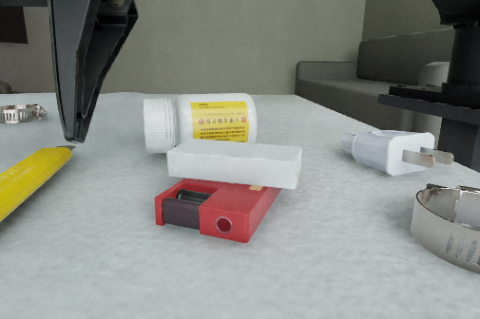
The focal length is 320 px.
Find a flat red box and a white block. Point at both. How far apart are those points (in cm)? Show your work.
Flat red box: at (182, 207), depth ≈ 10.6 cm
White block: at (244, 158), depth ≈ 11.9 cm
Gap in the image plane ≈ 2.6 cm
Depth gap = 11.9 − 10.6 = 1.3 cm
Total distance = √(gap in the image plane² + depth gap²) = √(2.6² + 1.3²) = 2.9 cm
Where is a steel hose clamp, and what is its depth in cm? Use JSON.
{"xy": [28, 109], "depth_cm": 29.1}
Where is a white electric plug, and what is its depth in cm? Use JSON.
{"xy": [410, 149], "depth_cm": 16.4}
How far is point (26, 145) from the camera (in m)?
0.214
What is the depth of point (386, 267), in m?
0.091
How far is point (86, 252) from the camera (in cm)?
9.7
